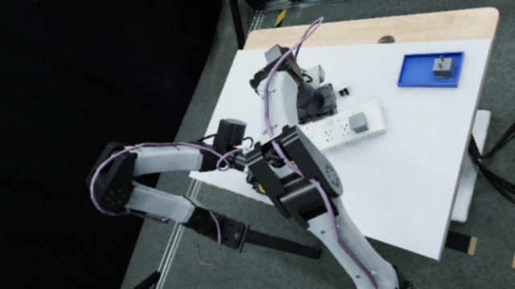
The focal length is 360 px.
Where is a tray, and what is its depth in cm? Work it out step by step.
Position in the image: (421, 65)
Endpoints: (400, 69), (461, 69)
Size in the image = 461 − 400 = 61 px
Actual size ≈ 13.5 cm
Distance from the camera = focal length × actual size ÷ size in the image = 360 × 13.5 ÷ 61 = 79.7 cm
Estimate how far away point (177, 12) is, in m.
2.255
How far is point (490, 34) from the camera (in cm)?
81.9
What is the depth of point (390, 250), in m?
1.349
